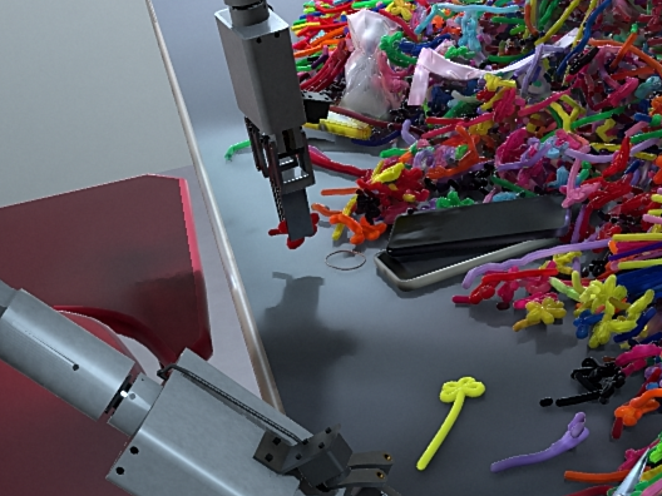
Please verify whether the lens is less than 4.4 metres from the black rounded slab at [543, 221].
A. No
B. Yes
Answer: B
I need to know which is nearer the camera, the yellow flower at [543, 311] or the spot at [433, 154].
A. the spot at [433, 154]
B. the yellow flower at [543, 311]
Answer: B
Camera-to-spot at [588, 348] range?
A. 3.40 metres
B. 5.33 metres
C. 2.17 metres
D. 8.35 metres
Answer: C
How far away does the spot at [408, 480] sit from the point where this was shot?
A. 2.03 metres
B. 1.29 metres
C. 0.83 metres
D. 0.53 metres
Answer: A
